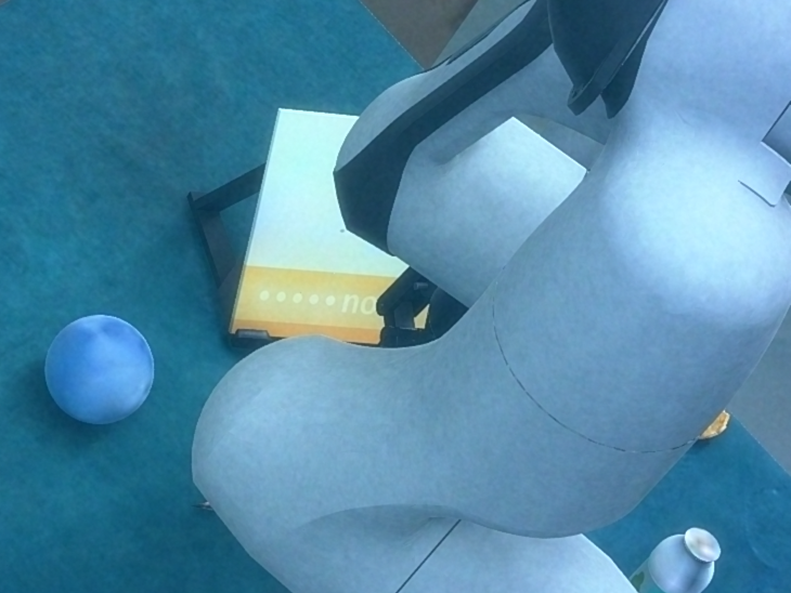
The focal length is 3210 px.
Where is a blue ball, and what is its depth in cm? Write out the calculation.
Pixel: (85, 371)
Opposite edges: (44, 369), (153, 369)
Span in the image = 153 - 44 = 109 px
True span ≈ 6.5 cm
Distance = focal length * true span / span in the image = 3210 * 6.5 / 109 = 191.4 cm
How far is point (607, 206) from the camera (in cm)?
128.0
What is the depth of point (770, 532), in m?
2.15
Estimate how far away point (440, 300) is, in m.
1.84
